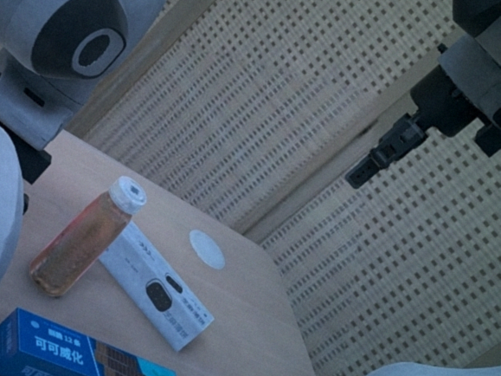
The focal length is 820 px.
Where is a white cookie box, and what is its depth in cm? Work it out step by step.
Position in the image: (136, 273)
Opposite edges: (135, 302), (173, 270)
Apparent size = √((173 - 135)² + (302 - 270)²) = 50 px
True size ≈ 6.3 cm
Distance from the camera = focal length × true size / apparent size = 820 × 6.3 / 50 = 103.3 cm
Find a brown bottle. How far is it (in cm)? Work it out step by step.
Position in the image: (104, 223)
Opposite edges: (63, 229), (95, 261)
Apparent size = √((95 - 63)² + (261 - 229)²) = 45 px
True size ≈ 5.0 cm
Distance from the camera = focal length × true size / apparent size = 820 × 5.0 / 45 = 91.1 cm
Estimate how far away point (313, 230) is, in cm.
156.3
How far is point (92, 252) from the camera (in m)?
0.90
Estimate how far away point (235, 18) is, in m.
1.75
